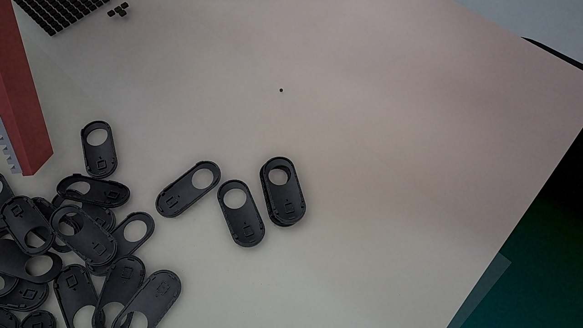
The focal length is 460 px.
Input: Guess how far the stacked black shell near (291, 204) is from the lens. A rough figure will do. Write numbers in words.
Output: Nineteen centimetres.
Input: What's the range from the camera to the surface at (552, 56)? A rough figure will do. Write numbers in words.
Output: Twenty-four centimetres.
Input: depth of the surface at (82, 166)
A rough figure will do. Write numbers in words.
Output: Twenty-one centimetres.
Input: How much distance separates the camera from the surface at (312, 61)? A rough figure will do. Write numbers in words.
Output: Twenty-four centimetres.
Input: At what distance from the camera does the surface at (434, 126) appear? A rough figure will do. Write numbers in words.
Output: Twenty-two centimetres.
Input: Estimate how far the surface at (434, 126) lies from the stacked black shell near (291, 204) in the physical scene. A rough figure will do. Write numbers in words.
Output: Eight centimetres.
